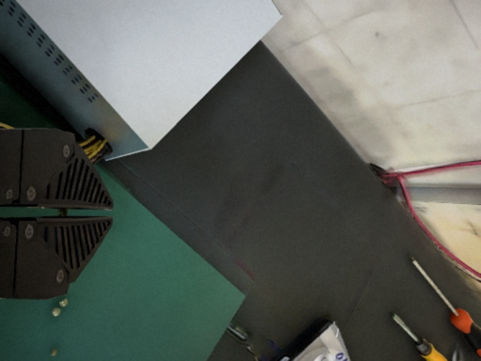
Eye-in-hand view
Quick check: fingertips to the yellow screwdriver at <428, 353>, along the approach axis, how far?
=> 30.2 centimetres
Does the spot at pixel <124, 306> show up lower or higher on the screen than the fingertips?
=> lower
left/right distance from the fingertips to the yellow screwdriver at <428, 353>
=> 26.5 centimetres to the right
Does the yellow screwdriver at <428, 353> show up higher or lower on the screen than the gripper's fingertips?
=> lower
